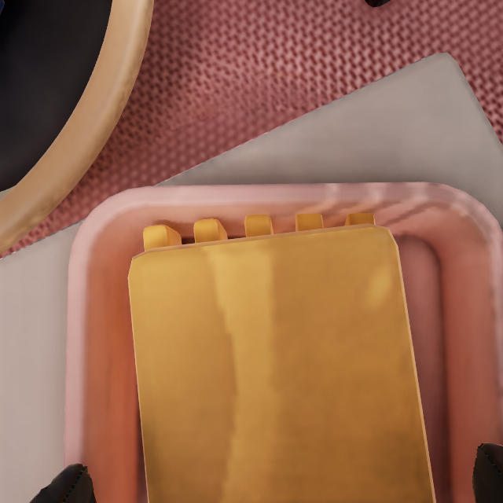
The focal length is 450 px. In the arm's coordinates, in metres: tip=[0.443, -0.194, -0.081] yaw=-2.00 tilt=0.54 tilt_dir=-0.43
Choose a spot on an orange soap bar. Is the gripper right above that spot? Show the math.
Orange soap bar: at (305, 353)
Where the gripper would land: (280, 465)
Error right in the image ~ 0.007 m
Error up in the image ~ 0.024 m
Image right, in the arm's axes = (cos(yaw), sin(yaw)) = (cos(-2.00), sin(-2.00)) = (-0.416, -0.909)
Image up, in the arm's axes = (-sin(yaw), cos(yaw)) = (0.909, -0.416)
Move = error right * image right + error up * image up = 0.007 * (-0.416, -0.909) + 0.024 * (0.909, -0.416) = (0.019, -0.016) m
Goal = tip + move = (0.443, -0.194) + (0.019, -0.016) = (0.462, -0.210) m
Length of the move = sqrt(0.019**2 + (-0.016)**2) = 0.025 m
Lined up (within 0.02 m)? 0.025 >= 0.02, so no
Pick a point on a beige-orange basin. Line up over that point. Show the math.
Beige-orange basin: at (61, 160)
Where the gripper would land: (280, 465)
Error right in the image ~ -0.101 m
Error up in the image ~ 0.111 m
Image right, in the arm's axes = (cos(yaw), sin(yaw)) = (cos(-2.00), sin(-2.00)) = (-0.416, -0.909)
Image up, in the arm's axes = (-sin(yaw), cos(yaw)) = (0.909, -0.416)
Move = error right * image right + error up * image up = -0.101 * (-0.416, -0.909) + 0.111 * (0.909, -0.416) = (0.143, 0.046) m
Goal = tip + move = (0.443, -0.194) + (0.143, 0.046) = (0.586, -0.148) m
Length of the move = sqrt(0.143**2 + 0.046**2) = 0.150 m
Lined up before moving (within 0.02 m)? 0.150 >= 0.02, so no
